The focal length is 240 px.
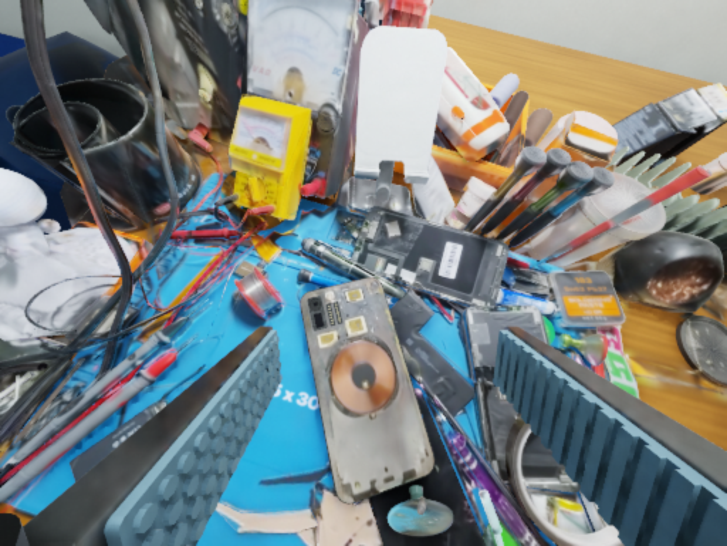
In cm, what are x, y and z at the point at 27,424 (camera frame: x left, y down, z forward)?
(23.8, 10.7, 17.1)

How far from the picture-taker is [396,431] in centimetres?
17.7

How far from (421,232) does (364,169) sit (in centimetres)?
8.3

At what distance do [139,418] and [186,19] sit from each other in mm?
297

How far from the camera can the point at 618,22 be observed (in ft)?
1.354

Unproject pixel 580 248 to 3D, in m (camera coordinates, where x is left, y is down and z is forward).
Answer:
(-0.199, -0.023, 0.221)

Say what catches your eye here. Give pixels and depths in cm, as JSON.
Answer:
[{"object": "yellow analog multimeter", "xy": [280, 130], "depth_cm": 19.1}, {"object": "white phone stand", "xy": [394, 128], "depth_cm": 17.8}, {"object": "clear suction cup", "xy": [405, 518], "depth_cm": 15.3}, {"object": "precision screwdriver", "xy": [541, 222], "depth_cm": 19.9}, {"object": "flat beige scrap", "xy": [297, 519], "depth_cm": 16.3}, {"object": "phone back housing", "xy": [352, 374], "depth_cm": 18.7}]

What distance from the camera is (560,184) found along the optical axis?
6.34 inches

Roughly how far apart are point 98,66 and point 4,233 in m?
0.668

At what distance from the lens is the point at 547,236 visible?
0.242m

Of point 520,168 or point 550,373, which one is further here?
point 520,168

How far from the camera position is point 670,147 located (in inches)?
11.85

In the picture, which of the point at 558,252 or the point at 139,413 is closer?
the point at 139,413

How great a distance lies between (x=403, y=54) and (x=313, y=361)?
8.87 inches

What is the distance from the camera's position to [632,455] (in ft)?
0.150

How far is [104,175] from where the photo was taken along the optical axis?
19.0 centimetres

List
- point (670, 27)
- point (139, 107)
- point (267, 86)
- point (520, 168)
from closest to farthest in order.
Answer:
1. point (520, 168)
2. point (267, 86)
3. point (139, 107)
4. point (670, 27)

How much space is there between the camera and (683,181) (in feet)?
0.452
